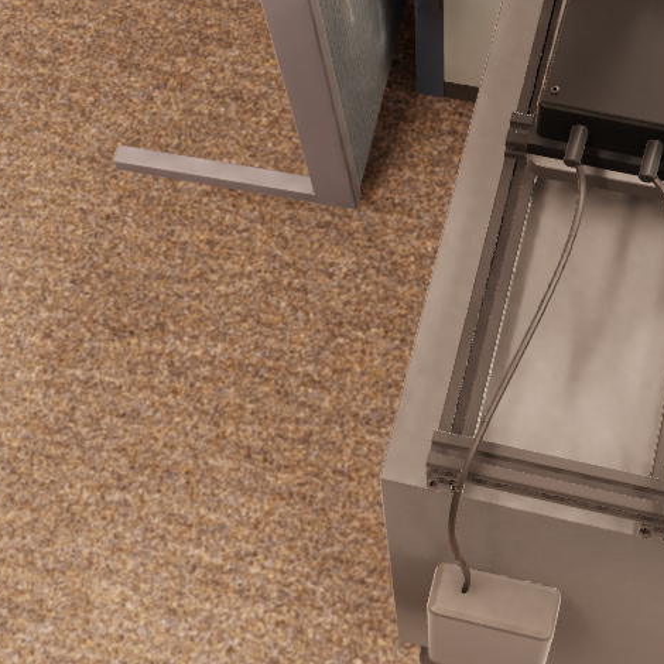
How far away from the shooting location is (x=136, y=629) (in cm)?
133.5

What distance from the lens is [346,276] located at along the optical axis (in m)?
1.457

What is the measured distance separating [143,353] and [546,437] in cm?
64.0

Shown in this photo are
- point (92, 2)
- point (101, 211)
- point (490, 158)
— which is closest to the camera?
point (490, 158)

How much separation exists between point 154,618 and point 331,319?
0.316 m

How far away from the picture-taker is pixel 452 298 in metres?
0.908

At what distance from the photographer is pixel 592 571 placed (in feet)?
3.038

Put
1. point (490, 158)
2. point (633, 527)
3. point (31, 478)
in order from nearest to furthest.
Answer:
point (633, 527), point (490, 158), point (31, 478)

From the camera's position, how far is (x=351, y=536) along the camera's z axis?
4.449ft

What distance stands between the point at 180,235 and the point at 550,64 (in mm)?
693

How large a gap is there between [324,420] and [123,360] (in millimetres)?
196

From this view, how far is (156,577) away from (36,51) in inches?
22.35

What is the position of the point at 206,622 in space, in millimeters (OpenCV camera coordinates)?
(-107, 249, 1334)

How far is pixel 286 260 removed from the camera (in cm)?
146.7

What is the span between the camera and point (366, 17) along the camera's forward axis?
4.607 feet

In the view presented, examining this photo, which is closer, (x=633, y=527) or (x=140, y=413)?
(x=633, y=527)

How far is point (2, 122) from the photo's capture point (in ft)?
5.085

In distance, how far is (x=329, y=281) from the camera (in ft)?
4.775

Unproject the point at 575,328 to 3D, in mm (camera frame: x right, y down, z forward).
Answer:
(139, -2, 895)

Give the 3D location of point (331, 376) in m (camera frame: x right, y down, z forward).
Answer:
(-0.001, 0.040, 1.417)

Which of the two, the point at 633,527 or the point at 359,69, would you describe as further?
the point at 359,69

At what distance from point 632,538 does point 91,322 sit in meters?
0.728

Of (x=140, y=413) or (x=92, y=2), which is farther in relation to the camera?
(x=92, y=2)
